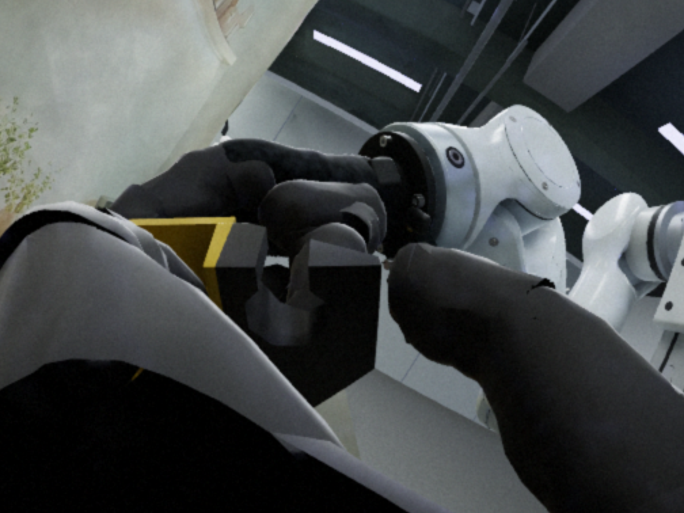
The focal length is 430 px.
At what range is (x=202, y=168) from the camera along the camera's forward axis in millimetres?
144

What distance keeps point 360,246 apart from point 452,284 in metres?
0.071

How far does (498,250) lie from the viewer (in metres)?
0.254

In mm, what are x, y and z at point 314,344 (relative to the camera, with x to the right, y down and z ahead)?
(-5, 18, 87)

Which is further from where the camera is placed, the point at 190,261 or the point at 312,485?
the point at 190,261

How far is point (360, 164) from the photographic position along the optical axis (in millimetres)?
201

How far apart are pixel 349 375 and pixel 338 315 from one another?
1.7 cm

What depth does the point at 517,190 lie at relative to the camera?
0.752ft

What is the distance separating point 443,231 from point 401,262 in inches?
5.24

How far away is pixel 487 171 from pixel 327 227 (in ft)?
0.374

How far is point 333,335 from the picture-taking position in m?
0.085

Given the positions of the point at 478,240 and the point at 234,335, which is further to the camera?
the point at 478,240

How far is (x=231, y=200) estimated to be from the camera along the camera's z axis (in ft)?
0.505

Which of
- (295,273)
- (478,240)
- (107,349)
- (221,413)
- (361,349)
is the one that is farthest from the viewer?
(478,240)

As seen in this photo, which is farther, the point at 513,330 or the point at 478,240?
the point at 478,240

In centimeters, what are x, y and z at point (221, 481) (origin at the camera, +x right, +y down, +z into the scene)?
(-1.0, 2.0, 3.3)

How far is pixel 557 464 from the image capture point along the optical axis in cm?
4.5

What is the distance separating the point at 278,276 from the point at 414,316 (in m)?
0.107

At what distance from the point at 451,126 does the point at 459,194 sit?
4.7cm

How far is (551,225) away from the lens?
0.316 metres

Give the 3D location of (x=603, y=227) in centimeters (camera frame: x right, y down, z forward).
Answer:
(37.0, -3.3, 53.1)

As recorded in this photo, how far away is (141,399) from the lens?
42 mm

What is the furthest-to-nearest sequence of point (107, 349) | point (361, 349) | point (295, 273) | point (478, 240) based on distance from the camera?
1. point (478, 240)
2. point (295, 273)
3. point (361, 349)
4. point (107, 349)
